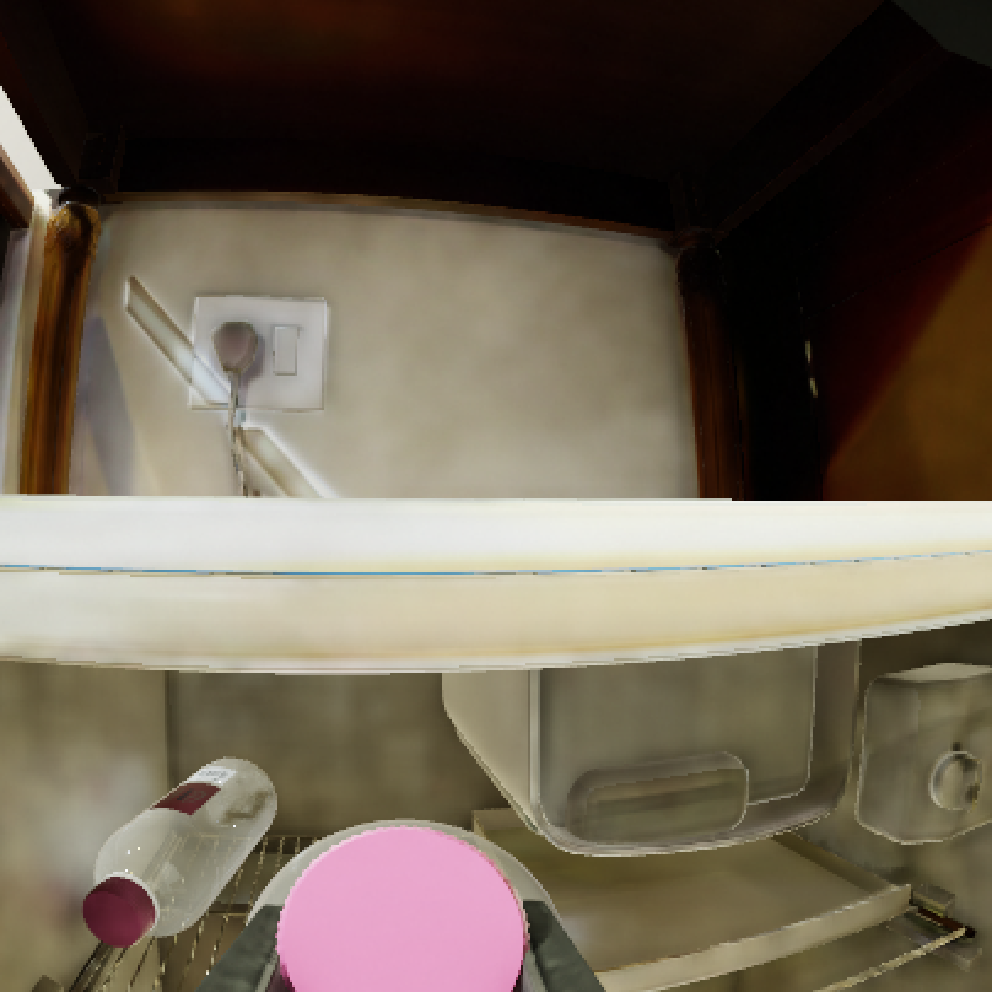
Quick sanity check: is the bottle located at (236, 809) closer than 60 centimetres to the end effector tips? yes
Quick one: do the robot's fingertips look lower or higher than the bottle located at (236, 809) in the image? lower
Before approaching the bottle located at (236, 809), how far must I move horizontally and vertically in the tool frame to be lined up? left by 9.6 centimetres, down by 19.6 centimetres
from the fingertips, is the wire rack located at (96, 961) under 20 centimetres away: no
